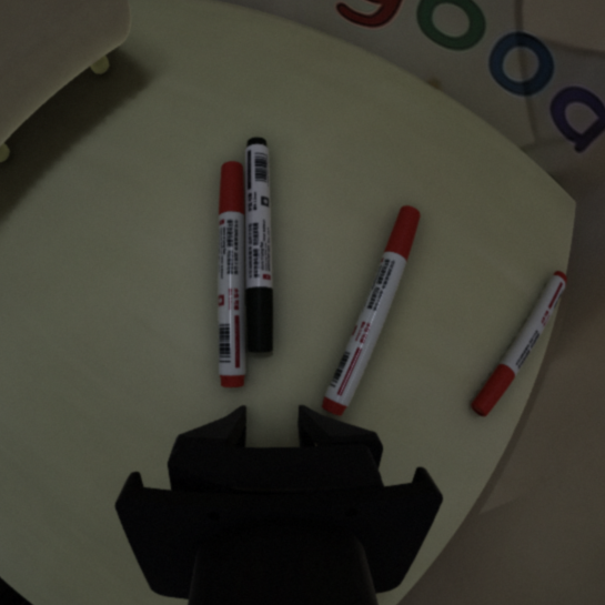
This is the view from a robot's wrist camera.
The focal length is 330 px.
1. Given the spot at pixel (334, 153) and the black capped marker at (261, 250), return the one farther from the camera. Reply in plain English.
Of the spot at pixel (334, 153) and the black capped marker at (261, 250), the more remote from the camera is the spot at pixel (334, 153).
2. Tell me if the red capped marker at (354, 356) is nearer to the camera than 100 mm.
no
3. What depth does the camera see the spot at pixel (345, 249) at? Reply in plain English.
The spot at pixel (345, 249) lies at roughly 212 mm from the camera.
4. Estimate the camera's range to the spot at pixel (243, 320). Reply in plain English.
From the viewpoint of this photo, the spot at pixel (243, 320) is 187 mm away.
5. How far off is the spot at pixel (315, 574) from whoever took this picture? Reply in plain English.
The camera's distance to the spot at pixel (315, 574) comes out to 63 mm.
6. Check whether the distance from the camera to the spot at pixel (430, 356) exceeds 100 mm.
yes
